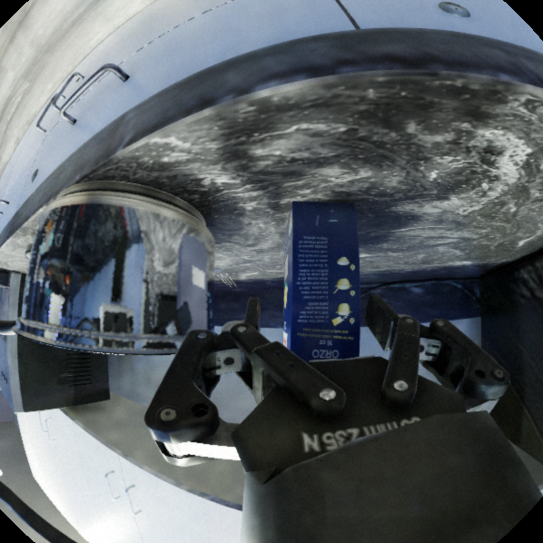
nearer the camera, the blue pasta box at [319, 266] or the silver pan at [108, 241] ... silver pan
point [244, 30] distance from viewpoint (m) ... 0.107
depth reading for point [362, 97] (m) ... 0.073
depth of point [254, 215] (m) ... 0.189
the silver pan at [108, 241] distance from the blue pasta box at [319, 266] (m) ... 0.125
